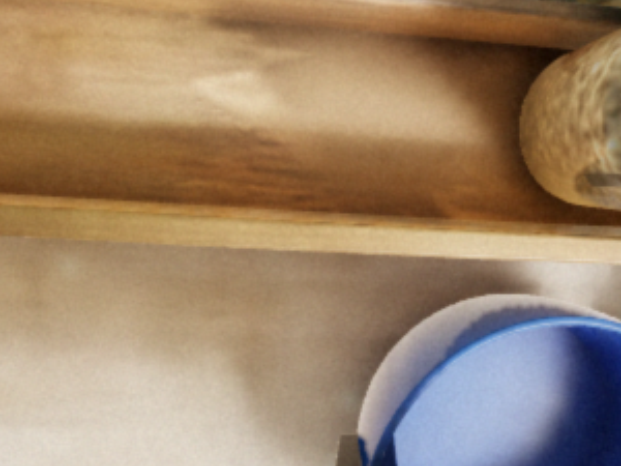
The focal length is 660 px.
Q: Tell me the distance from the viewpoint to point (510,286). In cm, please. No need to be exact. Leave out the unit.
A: 23
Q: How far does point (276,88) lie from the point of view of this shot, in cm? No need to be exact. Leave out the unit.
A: 21
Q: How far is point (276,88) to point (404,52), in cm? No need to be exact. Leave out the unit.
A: 4
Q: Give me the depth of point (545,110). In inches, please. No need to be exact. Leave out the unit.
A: 7
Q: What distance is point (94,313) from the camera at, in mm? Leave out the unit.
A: 225
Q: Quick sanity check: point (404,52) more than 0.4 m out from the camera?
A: Nope
